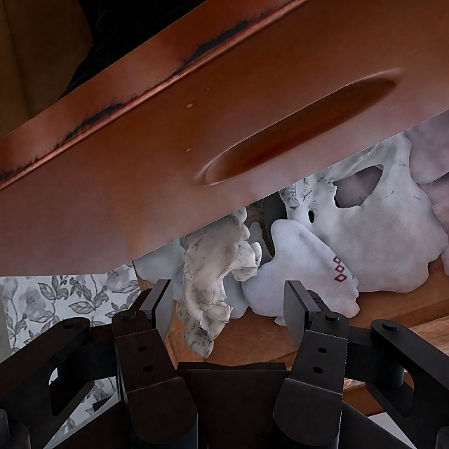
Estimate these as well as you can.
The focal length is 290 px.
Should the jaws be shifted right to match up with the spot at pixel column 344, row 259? yes
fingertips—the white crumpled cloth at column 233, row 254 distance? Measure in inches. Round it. My estimate: 3 in.
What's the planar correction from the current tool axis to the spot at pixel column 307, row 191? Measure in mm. The gripper should go 75 mm to the right and 47 mm up.
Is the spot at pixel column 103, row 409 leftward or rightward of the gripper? The answer is left.
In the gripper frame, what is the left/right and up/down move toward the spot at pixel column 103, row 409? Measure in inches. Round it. In the gripper's frame, pointing the fingers straight at the spot at pixel column 103, row 409 calls for a shift of 7 in to the left and 11 in down.
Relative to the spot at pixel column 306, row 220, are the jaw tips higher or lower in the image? In the image, the jaw tips appear lower than the spot at pixel column 306, row 220.
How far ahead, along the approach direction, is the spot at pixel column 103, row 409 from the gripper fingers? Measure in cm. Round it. That'd be 23 cm.
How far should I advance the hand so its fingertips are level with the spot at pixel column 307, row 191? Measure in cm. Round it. Roughly 13 cm ahead of the tips.
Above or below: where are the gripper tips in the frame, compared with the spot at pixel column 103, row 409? The gripper tips appear above the spot at pixel column 103, row 409 in the frame.
